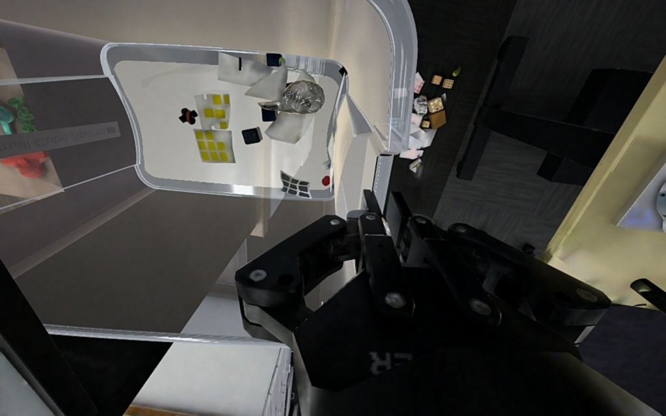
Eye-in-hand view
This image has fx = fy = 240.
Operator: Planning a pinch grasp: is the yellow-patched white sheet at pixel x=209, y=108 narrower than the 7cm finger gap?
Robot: yes
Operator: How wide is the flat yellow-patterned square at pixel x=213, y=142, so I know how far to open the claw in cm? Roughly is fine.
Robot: Close to 6cm.
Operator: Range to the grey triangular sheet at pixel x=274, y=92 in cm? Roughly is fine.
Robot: That's 36cm.
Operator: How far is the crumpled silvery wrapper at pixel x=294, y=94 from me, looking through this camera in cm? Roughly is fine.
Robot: That's 36cm.
